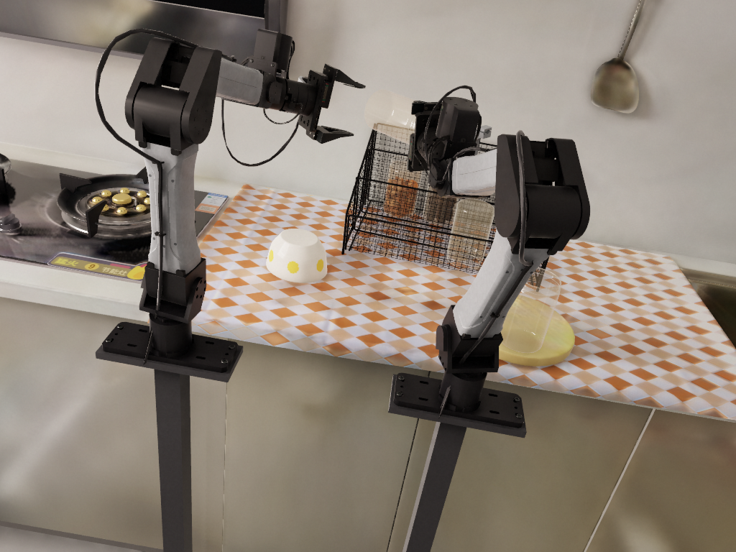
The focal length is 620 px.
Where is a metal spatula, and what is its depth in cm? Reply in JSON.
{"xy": [624, 93], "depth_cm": 139.3}
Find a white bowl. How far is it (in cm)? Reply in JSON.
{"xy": [298, 250], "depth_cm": 120.2}
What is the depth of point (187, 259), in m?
0.902
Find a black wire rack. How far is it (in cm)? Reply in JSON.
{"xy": [367, 154], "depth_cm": 143.1}
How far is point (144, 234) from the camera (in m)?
1.284
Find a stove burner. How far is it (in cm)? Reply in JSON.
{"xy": [75, 184], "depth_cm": 133.6}
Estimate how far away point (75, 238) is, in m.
1.231
